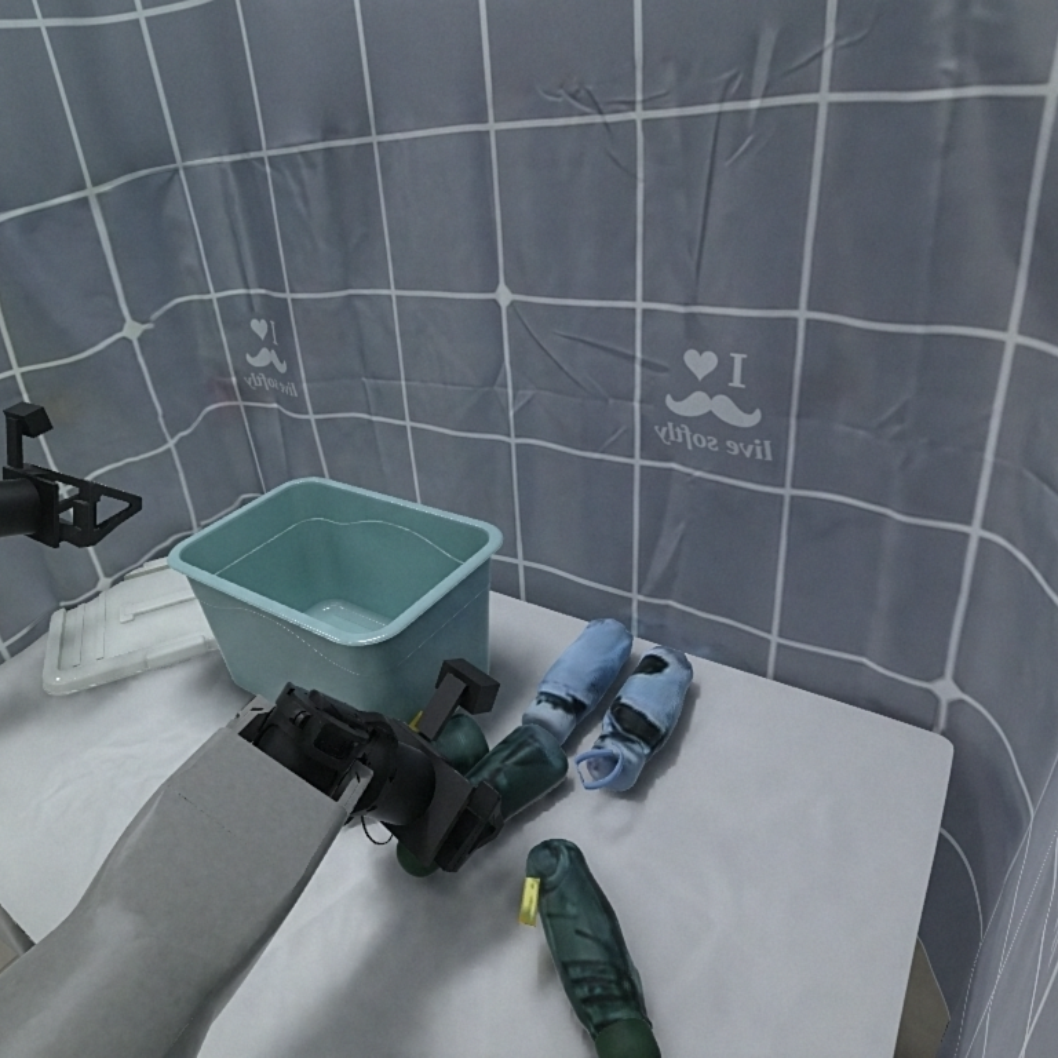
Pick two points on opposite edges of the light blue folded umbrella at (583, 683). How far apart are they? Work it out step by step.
Real span: about 5.7 cm
Edge pixels: (555, 662), (601, 696)
Span in pixels = sqrt((601 - 555)^2 + (696 - 662)^2) = 57 px
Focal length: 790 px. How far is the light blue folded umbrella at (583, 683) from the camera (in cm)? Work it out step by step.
Depth = focal length * real span / span in pixels = 790 * 5.7 / 57 = 79.0 cm
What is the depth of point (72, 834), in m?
0.748
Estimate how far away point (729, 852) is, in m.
0.641
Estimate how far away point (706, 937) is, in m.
0.583
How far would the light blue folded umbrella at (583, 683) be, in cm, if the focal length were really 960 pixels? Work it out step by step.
Depth = focal length * real span / span in pixels = 960 * 5.7 / 57 = 96.0 cm
